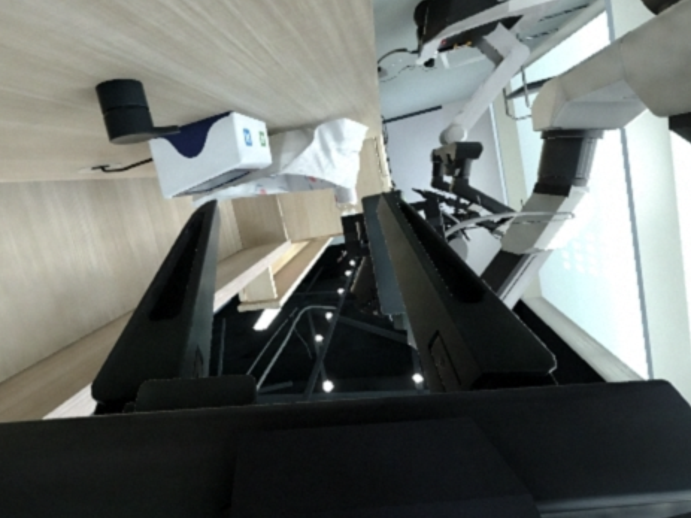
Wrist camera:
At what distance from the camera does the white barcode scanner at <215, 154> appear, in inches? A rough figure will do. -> 13 inches
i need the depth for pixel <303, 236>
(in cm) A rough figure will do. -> 106 centimetres
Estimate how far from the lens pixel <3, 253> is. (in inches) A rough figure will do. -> 15 inches
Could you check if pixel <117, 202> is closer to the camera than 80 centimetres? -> Yes
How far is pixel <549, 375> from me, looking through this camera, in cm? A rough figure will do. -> 8 centimetres
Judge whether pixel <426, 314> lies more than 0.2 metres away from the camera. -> No
